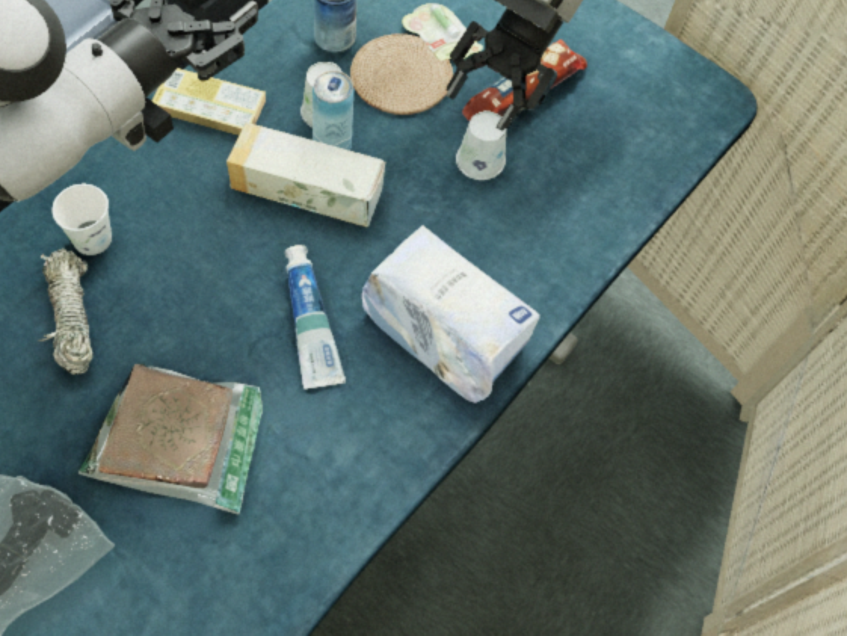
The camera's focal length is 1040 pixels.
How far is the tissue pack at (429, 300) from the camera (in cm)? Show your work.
Physical span ≈ 20.7 cm
Edge pixels: (380, 263), (510, 362)
Span in pixels = √((510 - 380)² + (362 - 263)²) = 163 px
Distance = focal length · physical span / span in pixels = 1040 · 20.7 / 163 = 132.1 cm
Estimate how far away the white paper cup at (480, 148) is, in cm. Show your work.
Physical span ≈ 9.9 cm
Edge pixels: (480, 112), (480, 179)
Span in pixels = 179 - 112 = 67 px
Distance = focal length · physical span / span in pixels = 1040 · 9.9 / 67 = 153.7 cm
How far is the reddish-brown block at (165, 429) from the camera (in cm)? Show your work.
Physical span ≈ 18.7 cm
Edge pixels: (105, 415), (252, 451)
Span in pixels = √((252 - 105)² + (451 - 415)²) = 151 px
Distance = focal length · physical span / span in pixels = 1040 · 18.7 / 151 = 128.8 cm
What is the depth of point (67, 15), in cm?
160.0
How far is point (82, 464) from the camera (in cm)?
128.8
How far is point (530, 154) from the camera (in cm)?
154.2
